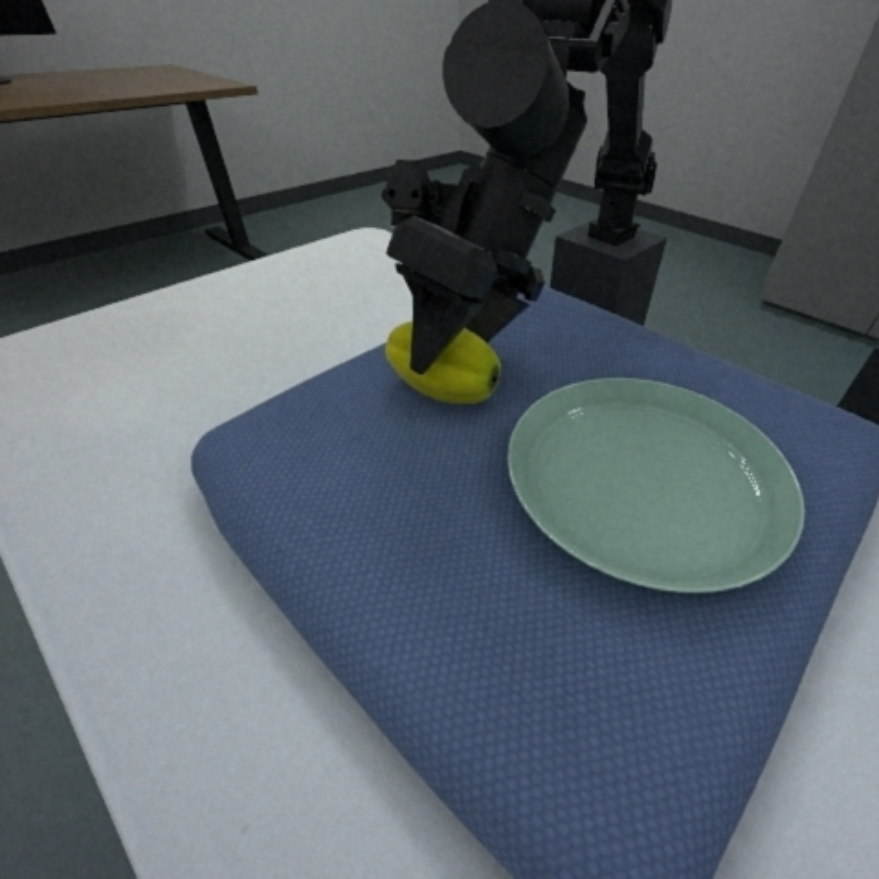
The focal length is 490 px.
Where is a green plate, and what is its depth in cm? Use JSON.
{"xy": [577, 465], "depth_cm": 36.4}
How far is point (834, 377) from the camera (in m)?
1.85
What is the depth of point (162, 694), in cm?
29.0
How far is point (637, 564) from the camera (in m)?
0.30
